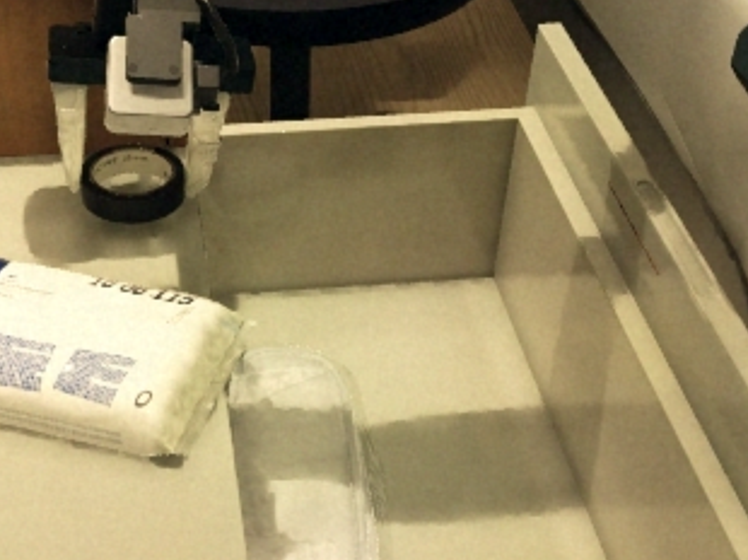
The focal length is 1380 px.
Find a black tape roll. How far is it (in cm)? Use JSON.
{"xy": [155, 160], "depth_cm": 82.7}
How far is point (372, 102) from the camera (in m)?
2.120
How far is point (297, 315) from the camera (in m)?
1.074
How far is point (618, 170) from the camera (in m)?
0.860
